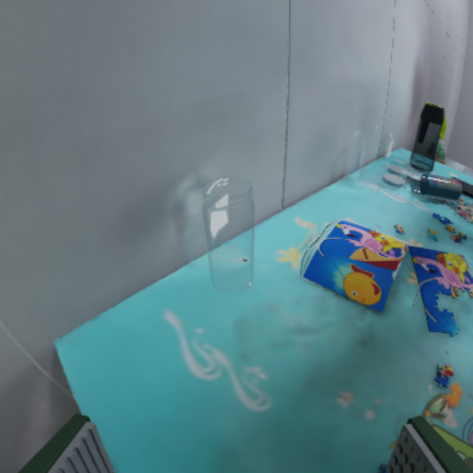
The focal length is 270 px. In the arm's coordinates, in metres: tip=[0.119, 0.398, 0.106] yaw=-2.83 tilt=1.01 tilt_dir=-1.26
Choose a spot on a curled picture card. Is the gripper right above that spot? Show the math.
Curled picture card: pixel (357, 275)
Going straight down, the gripper lands at: (250, 468)
Offset right in the image: about 0.119 m
Offset up in the image: about 0.190 m
Image right, in the arm's axes = (cos(yaw), sin(yaw)) = (cos(-2.83), sin(-2.83)) = (-0.952, -0.307)
Image up, in the arm's axes = (-sin(yaw), cos(yaw)) = (0.307, -0.952)
Move = offset right * image right + offset up * image up = 0.119 * (-0.952, -0.307) + 0.190 * (0.307, -0.952) = (-0.055, -0.217) m
Goal = tip + move = (0.119, 0.398) + (-0.055, -0.217) = (0.064, 0.181) m
Distance to move = sqrt((-0.055)^2 + (-0.217)^2) = 0.224 m
Lined up (within 0.02 m)? 0.224 >= 0.02, so no
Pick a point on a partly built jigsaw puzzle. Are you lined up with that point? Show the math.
Partly built jigsaw puzzle: pixel (445, 273)
Going straight down, the gripper lands at: (250, 468)
Offset right in the image: about 0.263 m
Offset up in the image: about 0.197 m
Image right, in the arm's axes = (cos(yaw), sin(yaw)) = (cos(-2.83), sin(-2.83)) = (-0.952, -0.307)
Image up, in the arm's axes = (-sin(yaw), cos(yaw)) = (0.307, -0.952)
Move = offset right * image right + offset up * image up = 0.263 * (-0.952, -0.307) + 0.197 * (0.307, -0.952) = (-0.190, -0.268) m
Goal = tip + move = (0.119, 0.398) + (-0.190, -0.268) = (-0.071, 0.130) m
Distance to move = sqrt((-0.190)^2 + (-0.268)^2) = 0.329 m
Lined up (within 0.02 m)? 0.329 >= 0.02, so no
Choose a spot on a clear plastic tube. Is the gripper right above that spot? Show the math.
Clear plastic tube: pixel (228, 250)
Going straight down, the gripper lands at: (250, 468)
Offset right in the image: about -0.021 m
Offset up in the image: about 0.173 m
Image right, in the arm's axes = (cos(yaw), sin(yaw)) = (cos(-2.83), sin(-2.83)) = (-0.952, -0.307)
Image up, in the arm's axes = (-sin(yaw), cos(yaw)) = (0.307, -0.952)
Move = offset right * image right + offset up * image up = -0.021 * (-0.952, -0.307) + 0.173 * (0.307, -0.952) = (0.073, -0.158) m
Goal = tip + move = (0.119, 0.398) + (0.073, -0.158) = (0.192, 0.240) m
Distance to move = sqrt(0.073^2 + (-0.158)^2) = 0.174 m
Lined up (within 0.02 m)? 0.174 >= 0.02, so no
